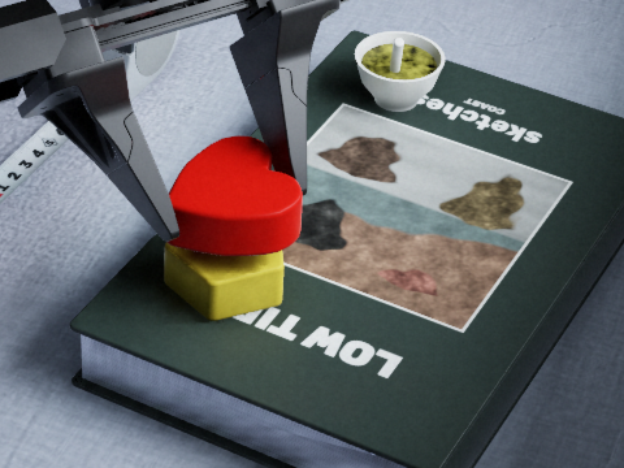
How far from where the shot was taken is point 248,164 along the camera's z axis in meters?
0.812

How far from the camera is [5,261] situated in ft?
2.927

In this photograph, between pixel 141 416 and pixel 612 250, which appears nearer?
pixel 141 416

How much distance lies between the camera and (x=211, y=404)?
2.637ft

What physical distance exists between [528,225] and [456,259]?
0.132ft

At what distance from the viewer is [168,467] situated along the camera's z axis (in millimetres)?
800

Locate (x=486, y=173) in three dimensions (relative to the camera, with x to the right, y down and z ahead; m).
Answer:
(0.077, -0.027, 0.903)

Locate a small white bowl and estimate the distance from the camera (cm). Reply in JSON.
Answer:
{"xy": [394, 53], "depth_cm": 91.5}

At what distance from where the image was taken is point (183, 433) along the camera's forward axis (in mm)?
815

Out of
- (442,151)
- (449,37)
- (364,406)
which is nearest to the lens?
(364,406)

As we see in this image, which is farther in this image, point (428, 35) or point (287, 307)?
point (428, 35)

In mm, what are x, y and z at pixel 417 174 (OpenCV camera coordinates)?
(46, -26, 900)

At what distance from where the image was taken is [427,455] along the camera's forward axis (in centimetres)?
76.6

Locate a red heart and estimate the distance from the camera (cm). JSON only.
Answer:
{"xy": [248, 202], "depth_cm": 79.4}

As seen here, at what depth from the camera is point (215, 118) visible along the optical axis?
982 mm

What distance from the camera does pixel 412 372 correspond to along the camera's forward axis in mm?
801

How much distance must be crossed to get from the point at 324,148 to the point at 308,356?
137 mm

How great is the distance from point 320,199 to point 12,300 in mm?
139

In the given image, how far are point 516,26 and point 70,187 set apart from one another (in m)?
0.262
